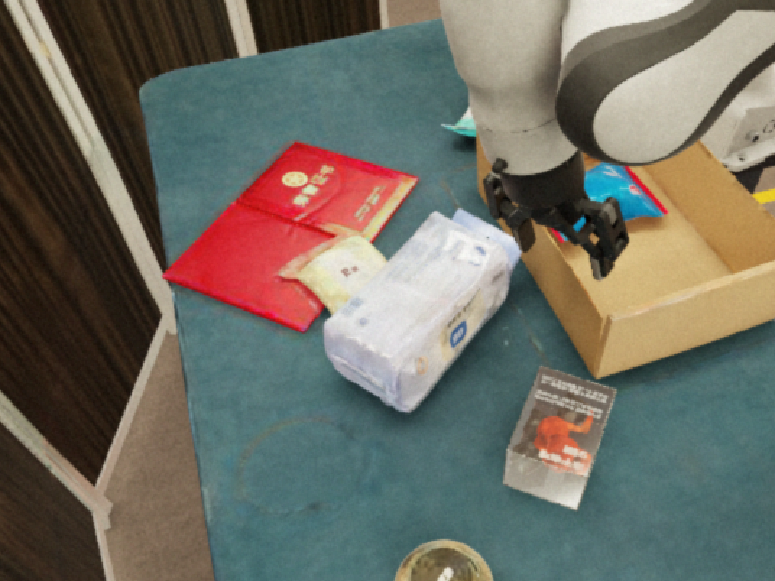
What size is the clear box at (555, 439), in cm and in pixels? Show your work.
Physical size ≈ 13.1 cm
Opposite edges: (536, 496), (576, 377)
Size in the image = √((576 - 536)² + (496 - 377)²) = 126 px
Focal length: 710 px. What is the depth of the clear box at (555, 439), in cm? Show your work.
Depth = focal length × physical size / size in the image = 710 × 13.1 / 126 = 73.8 cm
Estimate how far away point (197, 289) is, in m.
0.917
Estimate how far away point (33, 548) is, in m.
1.085
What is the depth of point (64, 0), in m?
1.255
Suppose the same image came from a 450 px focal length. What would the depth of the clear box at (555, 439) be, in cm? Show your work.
Depth = focal length × physical size / size in the image = 450 × 13.1 / 126 = 46.8 cm
